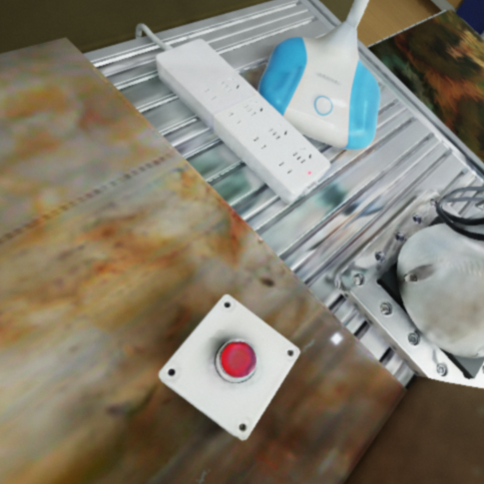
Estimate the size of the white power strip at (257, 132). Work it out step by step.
Physical size ≈ 24.6 cm
Edges: (167, 44), (313, 188)
Apparent size = √((313 - 167)² + (188 - 44)²) = 205 px
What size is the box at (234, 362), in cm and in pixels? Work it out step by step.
Physical size ≈ 7.3 cm
Edges: (199, 410), (265, 323)
Apparent size = √((265 - 199)² + (410 - 323)²) = 109 px
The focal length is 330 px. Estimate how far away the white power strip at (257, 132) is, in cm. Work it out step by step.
Depth = focal length · physical size / apparent size = 330 · 24.6 / 205 = 39.6 cm
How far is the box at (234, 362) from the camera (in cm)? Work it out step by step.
Depth = focal length · physical size / apparent size = 330 · 7.3 / 109 = 22.1 cm
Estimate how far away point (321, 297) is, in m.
0.367
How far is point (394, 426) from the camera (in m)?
0.323
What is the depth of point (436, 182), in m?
0.499
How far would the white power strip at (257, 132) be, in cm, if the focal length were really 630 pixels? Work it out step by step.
Depth = focal length · physical size / apparent size = 630 · 24.6 / 205 = 75.6 cm
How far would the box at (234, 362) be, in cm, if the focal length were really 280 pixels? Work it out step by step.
Depth = focal length · physical size / apparent size = 280 · 7.3 / 109 = 18.8 cm
